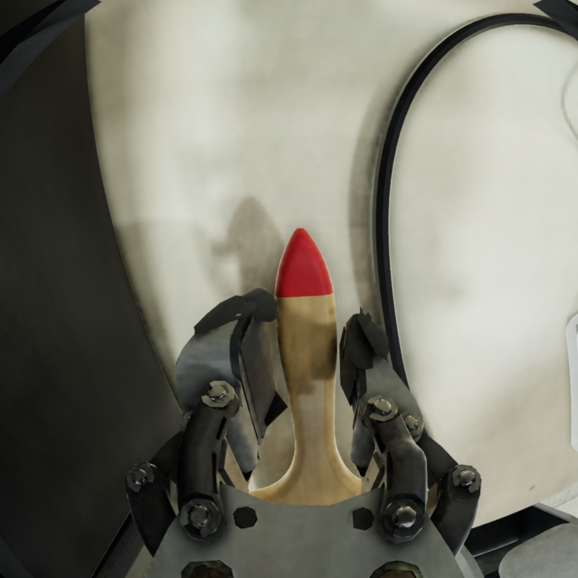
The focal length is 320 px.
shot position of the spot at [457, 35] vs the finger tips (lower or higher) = higher
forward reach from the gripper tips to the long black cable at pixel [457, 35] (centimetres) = 6.3
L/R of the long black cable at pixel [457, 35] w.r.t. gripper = right
